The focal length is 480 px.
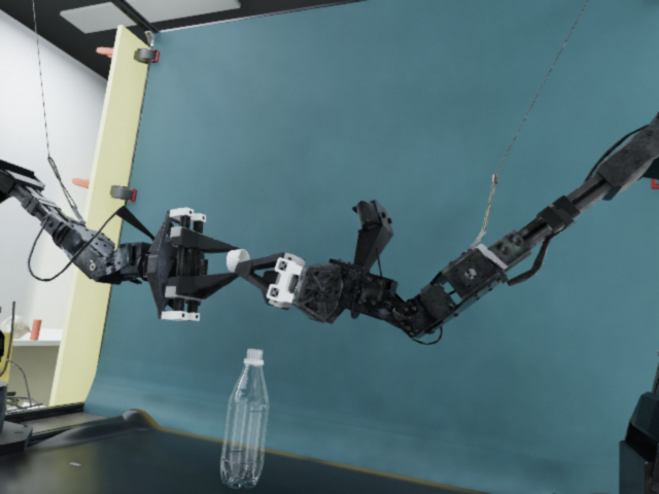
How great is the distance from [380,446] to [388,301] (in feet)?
1.624

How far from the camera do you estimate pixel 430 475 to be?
2.778ft

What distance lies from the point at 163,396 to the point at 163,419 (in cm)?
5.0

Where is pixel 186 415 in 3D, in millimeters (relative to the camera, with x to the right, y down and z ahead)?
(-311, 367, 1039)

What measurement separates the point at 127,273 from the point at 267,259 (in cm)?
25.2

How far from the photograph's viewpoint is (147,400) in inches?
42.72

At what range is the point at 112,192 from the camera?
1.251 meters

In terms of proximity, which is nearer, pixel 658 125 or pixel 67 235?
pixel 658 125

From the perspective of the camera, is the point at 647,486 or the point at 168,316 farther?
the point at 168,316

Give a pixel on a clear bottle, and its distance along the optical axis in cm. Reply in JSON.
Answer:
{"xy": [250, 438], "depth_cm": 71.7}

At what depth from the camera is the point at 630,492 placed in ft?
1.427

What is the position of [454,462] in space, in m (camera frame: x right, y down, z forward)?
(0.222, 0.382, 0.844)

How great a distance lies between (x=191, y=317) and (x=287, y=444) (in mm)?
435

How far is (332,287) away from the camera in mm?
549

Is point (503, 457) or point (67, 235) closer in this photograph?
point (67, 235)

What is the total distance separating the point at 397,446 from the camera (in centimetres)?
88.4

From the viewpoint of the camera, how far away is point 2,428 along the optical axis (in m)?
0.791

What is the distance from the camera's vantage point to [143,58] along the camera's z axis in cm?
129.2
